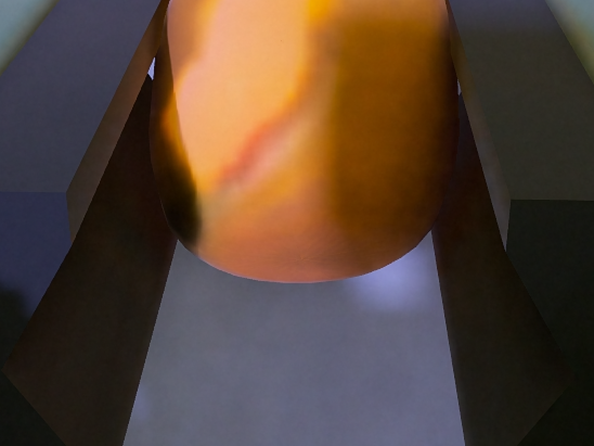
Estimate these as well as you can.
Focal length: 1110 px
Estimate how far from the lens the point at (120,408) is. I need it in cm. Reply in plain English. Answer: In this image, the depth of the point at (120,408) is roughly 7.0cm.
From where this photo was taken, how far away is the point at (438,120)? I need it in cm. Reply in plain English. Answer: From the look of it, the point at (438,120) is 8.0cm from the camera.
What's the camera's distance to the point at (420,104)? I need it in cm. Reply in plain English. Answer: The camera's distance to the point at (420,104) comes out to 7.8cm.
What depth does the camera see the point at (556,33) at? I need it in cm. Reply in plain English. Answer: The depth of the point at (556,33) is 7.8cm.
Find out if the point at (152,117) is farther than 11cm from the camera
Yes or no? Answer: No
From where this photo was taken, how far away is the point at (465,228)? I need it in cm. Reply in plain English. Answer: The point at (465,228) has a depth from the camera of 8.5cm.
